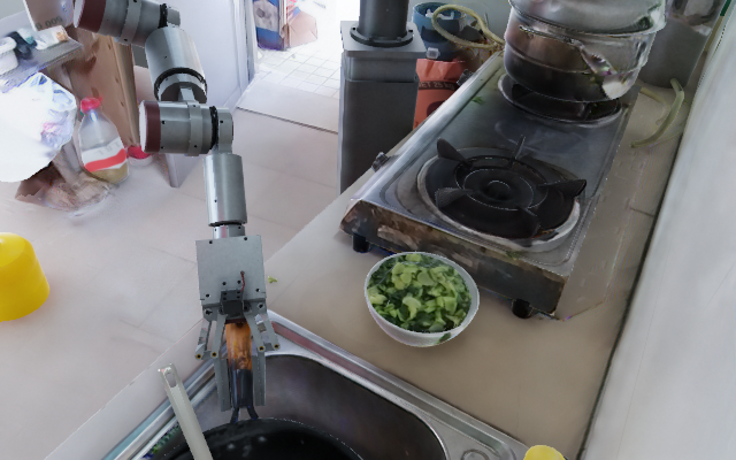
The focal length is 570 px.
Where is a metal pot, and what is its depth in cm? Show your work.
Location: (527, 59)
Endpoints: (504, 47), (647, 60)
Size in the image = sqrt((647 - 504)^2 + (60 - 47)^2) = 144 px
Physical size: about 26.4 cm
Depth = focal length * physical size / size in the image = 570 * 26.4 / 144 = 104.5 cm
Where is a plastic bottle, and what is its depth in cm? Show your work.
Location: (96, 135)
Endpoints: (85, 99), (113, 183)
Size in the image = sqrt((113 - 85)^2 + (183 - 99)^2) = 89 px
Physical size: about 31.7 cm
Depth = focal length * physical size / size in the image = 570 * 31.7 / 89 = 203.0 cm
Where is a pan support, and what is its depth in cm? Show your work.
Location: (553, 208)
Endpoints: (434, 160), (574, 209)
Size in the image = sqrt((574 - 434)^2 + (209 - 160)^2) = 148 px
Physical size: about 23.7 cm
Depth = focal length * physical size / size in the image = 570 * 23.7 / 148 = 91.3 cm
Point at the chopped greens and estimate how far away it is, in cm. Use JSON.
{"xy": [418, 283], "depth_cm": 75.8}
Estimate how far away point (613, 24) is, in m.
0.97
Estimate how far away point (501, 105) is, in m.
1.16
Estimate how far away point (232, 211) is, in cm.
72.1
